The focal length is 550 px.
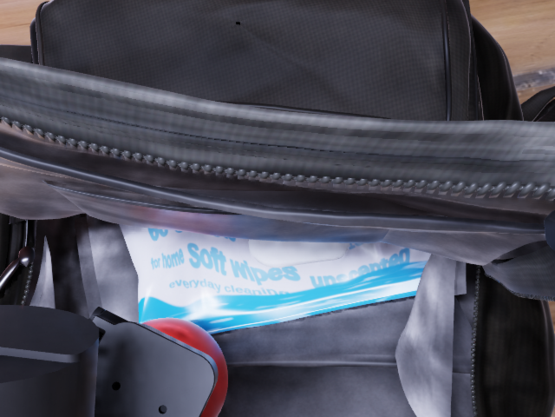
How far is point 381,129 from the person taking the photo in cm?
12.6

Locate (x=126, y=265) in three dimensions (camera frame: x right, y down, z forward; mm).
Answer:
(-113, 42, 408)

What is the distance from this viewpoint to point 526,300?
338 mm

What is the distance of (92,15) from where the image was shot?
374mm

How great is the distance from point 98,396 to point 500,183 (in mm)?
163

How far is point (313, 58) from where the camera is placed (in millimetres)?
348

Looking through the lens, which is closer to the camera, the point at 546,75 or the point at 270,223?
the point at 270,223

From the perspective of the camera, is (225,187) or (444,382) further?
(444,382)

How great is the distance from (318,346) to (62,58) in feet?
0.87

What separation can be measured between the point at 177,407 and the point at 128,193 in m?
0.09

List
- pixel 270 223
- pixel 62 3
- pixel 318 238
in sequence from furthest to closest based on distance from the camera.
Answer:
pixel 62 3, pixel 318 238, pixel 270 223

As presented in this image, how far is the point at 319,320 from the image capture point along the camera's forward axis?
1.284ft

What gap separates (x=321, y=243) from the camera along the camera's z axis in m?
0.38

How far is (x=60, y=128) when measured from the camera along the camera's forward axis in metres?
0.14

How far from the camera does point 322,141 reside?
0.13 meters

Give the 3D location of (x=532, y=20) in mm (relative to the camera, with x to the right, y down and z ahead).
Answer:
(282, -207, 604)

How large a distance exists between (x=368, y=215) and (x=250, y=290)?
8.69 inches

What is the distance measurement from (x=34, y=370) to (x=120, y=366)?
0.284ft

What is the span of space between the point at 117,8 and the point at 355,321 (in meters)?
0.27

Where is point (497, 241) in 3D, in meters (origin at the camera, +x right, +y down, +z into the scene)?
(0.091, 0.014, 0.226)

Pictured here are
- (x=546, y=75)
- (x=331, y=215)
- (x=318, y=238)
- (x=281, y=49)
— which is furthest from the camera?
(x=546, y=75)

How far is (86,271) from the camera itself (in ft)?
1.35

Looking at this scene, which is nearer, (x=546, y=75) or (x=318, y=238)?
(x=318, y=238)
